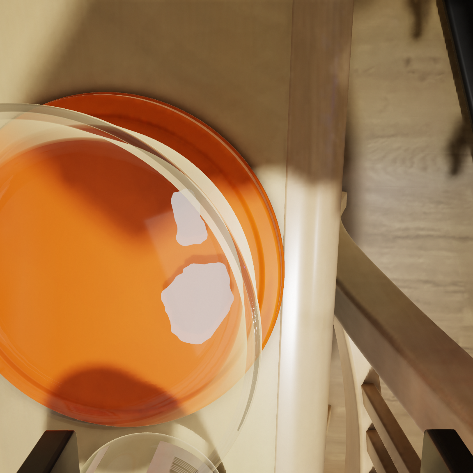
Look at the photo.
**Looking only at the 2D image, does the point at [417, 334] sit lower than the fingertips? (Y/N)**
N

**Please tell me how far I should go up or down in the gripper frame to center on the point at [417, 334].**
down by 3.8 cm

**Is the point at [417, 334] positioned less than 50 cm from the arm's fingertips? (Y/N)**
Y

